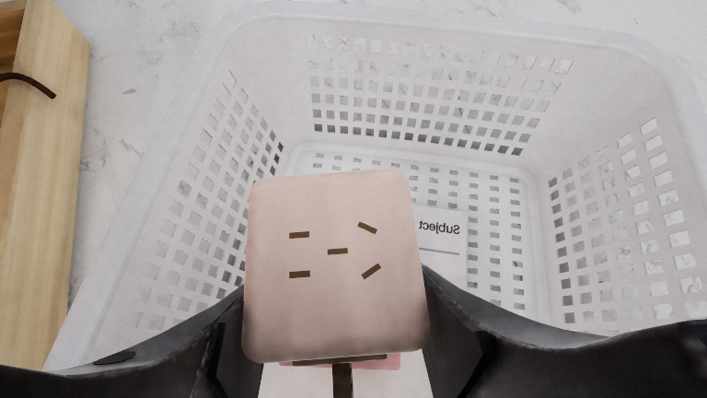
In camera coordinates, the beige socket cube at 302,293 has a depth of 0.10 meters.
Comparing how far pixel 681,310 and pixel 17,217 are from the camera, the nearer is pixel 681,310.
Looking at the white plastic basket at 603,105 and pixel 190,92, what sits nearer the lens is pixel 190,92.
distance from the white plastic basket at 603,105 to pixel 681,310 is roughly 0.12 meters
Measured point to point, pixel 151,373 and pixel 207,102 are 0.15 meters apart.
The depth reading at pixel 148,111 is 0.31 meters.
